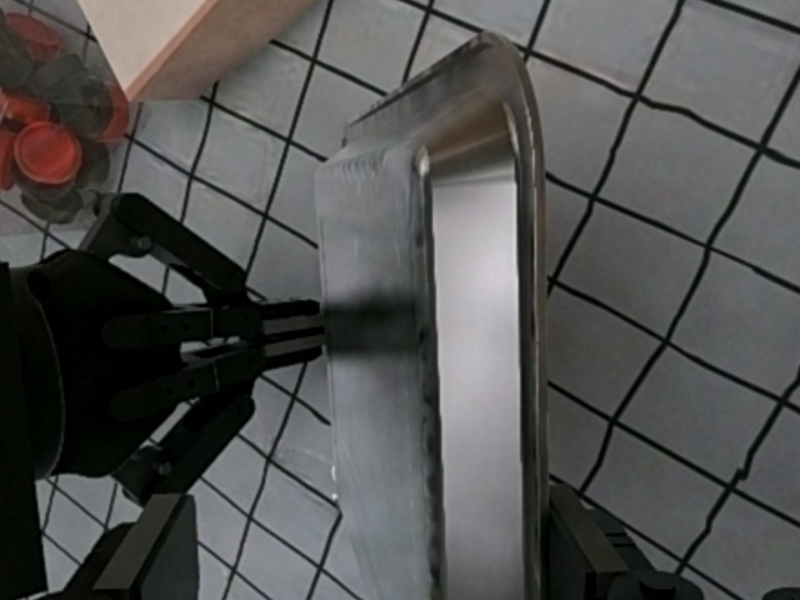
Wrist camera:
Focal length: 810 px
Operator: Which side of the fingers is the spot at pixel 237,488 on, and how far over?
A: right by 0.064 meters
B: left by 0.064 meters
Robot: B
Operator: Which side of the fingers is the spot at pixel 286,115 on, and how far over?
A: left by 0.031 meters
B: right by 0.031 meters
Robot: A
Operator: Which side of the fingers is the spot at pixel 384,177 on, and how far over in metres?
Robot: right by 0.005 meters
Operator: In the direction the gripper is pointing, how far off is the spot at pixel 286,115?
A: 0.463 meters
B: 0.248 meters
Robot: B
Operator: What's the approach distance from the fingertips to the spot at pixel 384,177?
A: 0.004 meters
B: 0.028 meters
C: 0.007 meters
D: 0.014 meters
Robot: B
Operator: Report the distance the spot at pixel 237,488 lies ahead of the fingertips along the gripper's heading.
A: 0.528 meters
B: 0.269 meters
Robot: B
